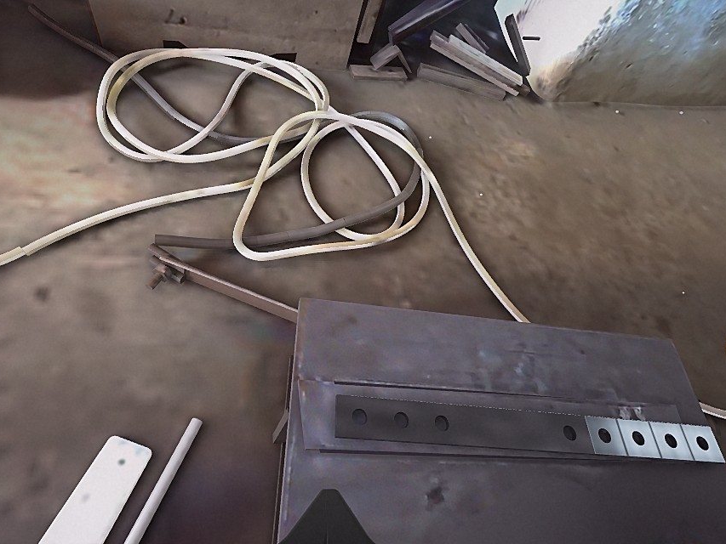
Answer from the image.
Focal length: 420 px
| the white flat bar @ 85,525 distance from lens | 31 centimeters. |
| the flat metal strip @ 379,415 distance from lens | 31 centimeters. |
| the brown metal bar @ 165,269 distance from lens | 42 centimeters. |
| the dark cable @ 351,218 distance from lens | 52 centimeters. |
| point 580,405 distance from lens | 37 centimeters. |
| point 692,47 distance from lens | 83 centimeters. |
